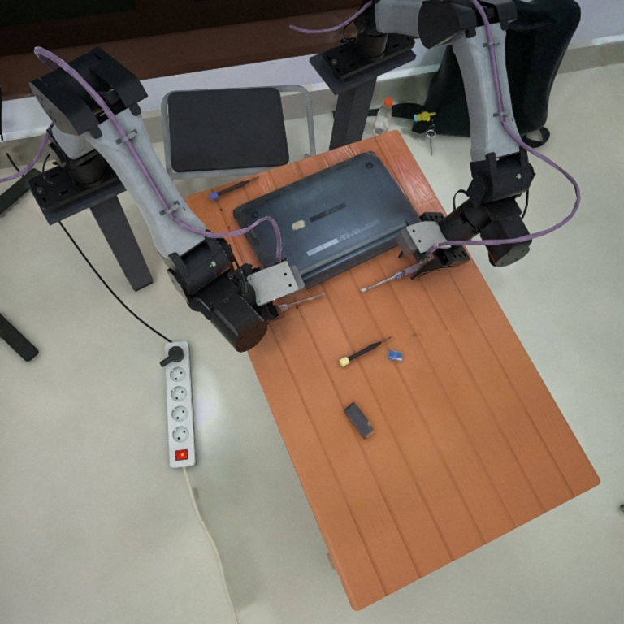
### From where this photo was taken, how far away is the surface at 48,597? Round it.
1.2 m.

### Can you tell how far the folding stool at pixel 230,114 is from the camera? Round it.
1.3 m.

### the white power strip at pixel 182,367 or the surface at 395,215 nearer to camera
The surface at 395,215.

